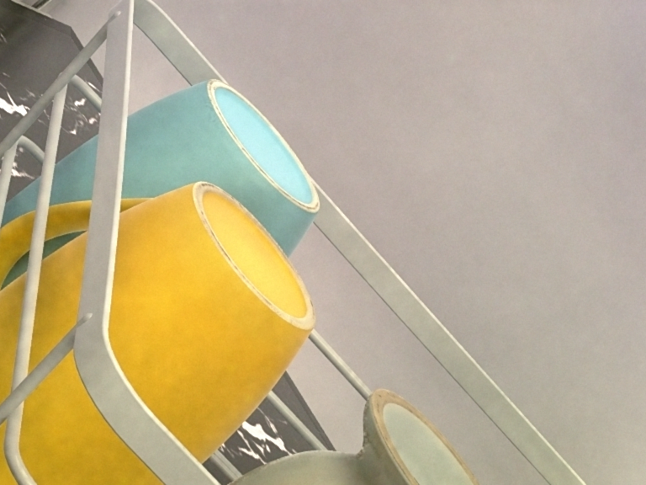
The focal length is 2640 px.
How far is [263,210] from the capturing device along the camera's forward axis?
2.812 feet

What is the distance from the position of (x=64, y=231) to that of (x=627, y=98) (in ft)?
1.405

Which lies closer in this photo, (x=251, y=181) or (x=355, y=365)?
(x=251, y=181)

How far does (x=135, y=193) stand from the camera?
2.804ft

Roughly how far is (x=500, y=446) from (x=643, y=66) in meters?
0.186

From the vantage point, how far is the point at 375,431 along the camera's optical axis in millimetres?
807

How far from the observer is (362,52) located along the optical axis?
1265 mm

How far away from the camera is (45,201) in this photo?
2.685 ft

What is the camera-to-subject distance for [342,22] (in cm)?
127.1

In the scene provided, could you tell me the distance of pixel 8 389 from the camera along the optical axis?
774 mm

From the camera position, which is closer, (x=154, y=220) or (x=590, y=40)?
(x=154, y=220)

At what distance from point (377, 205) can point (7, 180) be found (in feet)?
1.271

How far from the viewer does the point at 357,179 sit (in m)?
1.257

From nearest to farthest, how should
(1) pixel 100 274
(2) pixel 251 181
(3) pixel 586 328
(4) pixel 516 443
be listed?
(1) pixel 100 274
(2) pixel 251 181
(4) pixel 516 443
(3) pixel 586 328

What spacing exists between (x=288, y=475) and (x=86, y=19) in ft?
1.782

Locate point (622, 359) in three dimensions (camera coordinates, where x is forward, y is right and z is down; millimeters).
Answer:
(1197, 136, 53)

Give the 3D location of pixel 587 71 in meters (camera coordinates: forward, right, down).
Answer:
(1.222, 0.122, -0.079)

